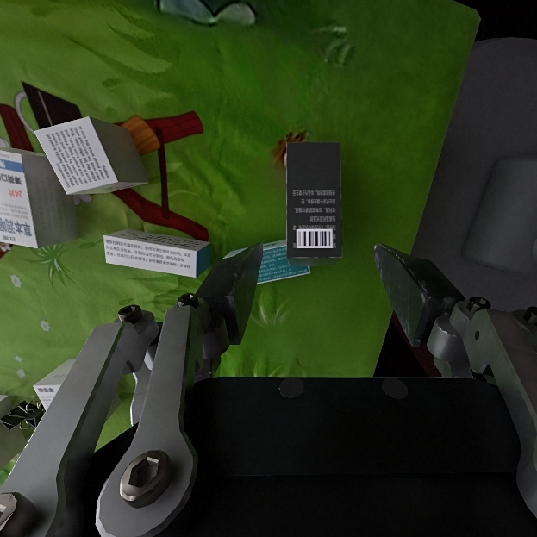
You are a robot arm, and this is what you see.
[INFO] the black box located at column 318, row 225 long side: 8.4 cm
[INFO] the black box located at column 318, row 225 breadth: 3.7 cm
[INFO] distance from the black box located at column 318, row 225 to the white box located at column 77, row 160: 16.9 cm
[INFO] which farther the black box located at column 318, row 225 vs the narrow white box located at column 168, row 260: the narrow white box
